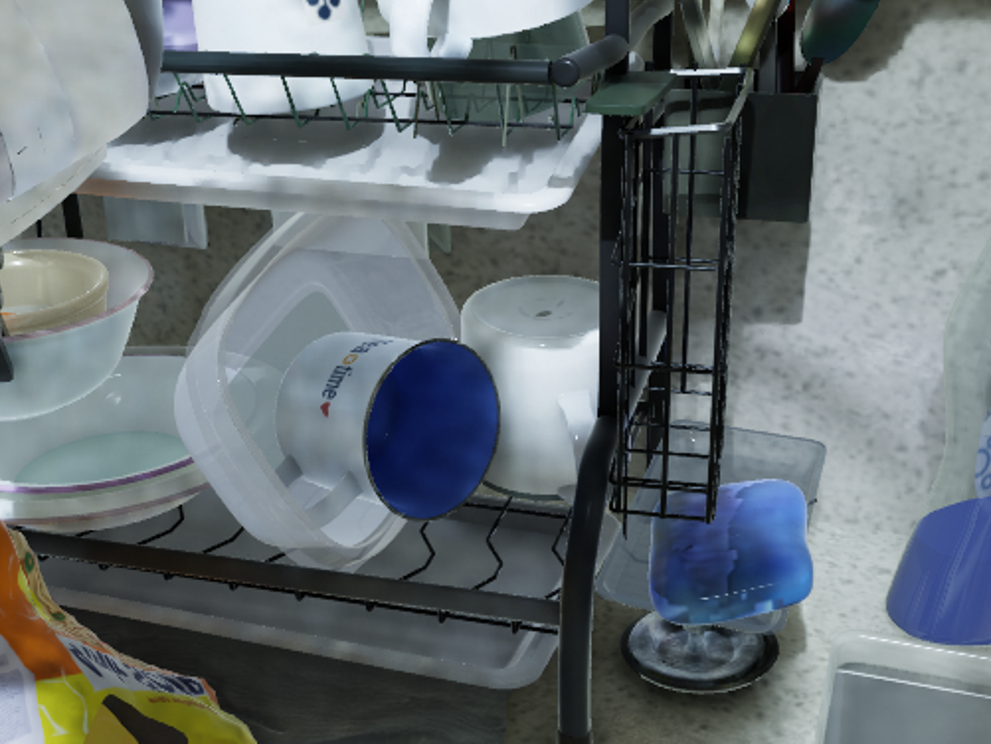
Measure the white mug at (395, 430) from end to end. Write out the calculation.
Actual span ≈ 12.2 cm
Opposite edges: (274, 430), (499, 430)
Span in the image = 499 - 274 = 225 px
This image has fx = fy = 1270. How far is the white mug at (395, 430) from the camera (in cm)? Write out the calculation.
Depth = focal length × actual span / span in the image = 1270 × 12.2 / 225 = 68.9 cm
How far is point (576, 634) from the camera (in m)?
0.574
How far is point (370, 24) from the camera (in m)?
0.807
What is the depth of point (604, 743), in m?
0.618
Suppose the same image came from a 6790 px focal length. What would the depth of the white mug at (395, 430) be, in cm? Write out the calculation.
Depth = focal length × actual span / span in the image = 6790 × 12.2 / 225 = 368.2 cm
